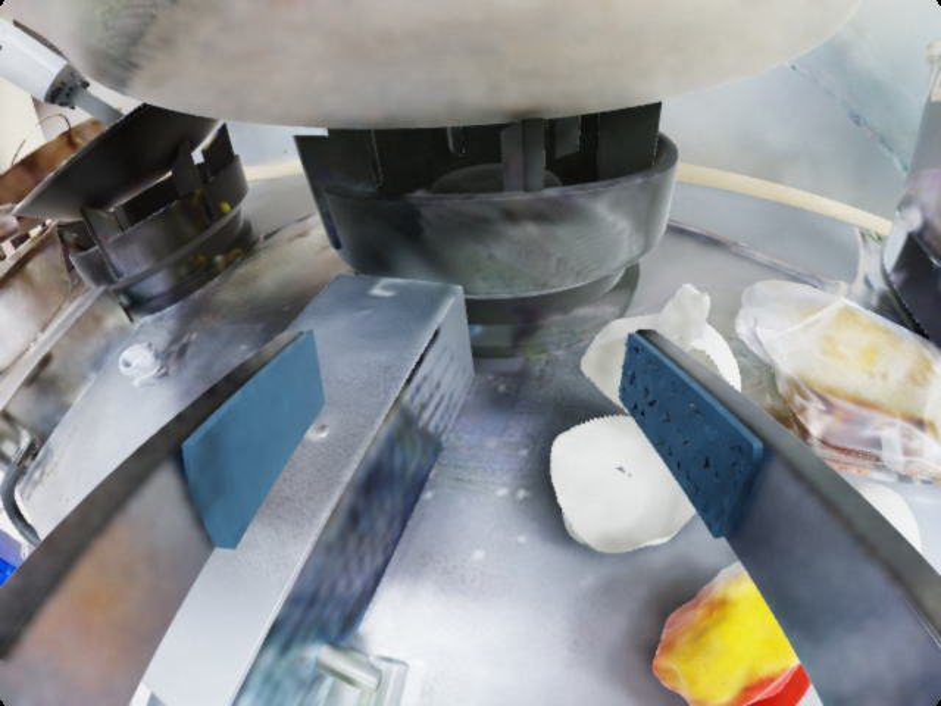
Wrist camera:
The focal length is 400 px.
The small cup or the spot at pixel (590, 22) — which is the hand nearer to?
the spot at pixel (590, 22)
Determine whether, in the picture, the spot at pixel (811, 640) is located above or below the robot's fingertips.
below
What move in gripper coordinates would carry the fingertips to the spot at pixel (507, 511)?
right: 0.020 m, down: 0.111 m, forward: 0.070 m
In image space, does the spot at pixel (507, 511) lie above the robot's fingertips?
no
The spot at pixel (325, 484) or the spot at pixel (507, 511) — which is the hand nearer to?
the spot at pixel (325, 484)
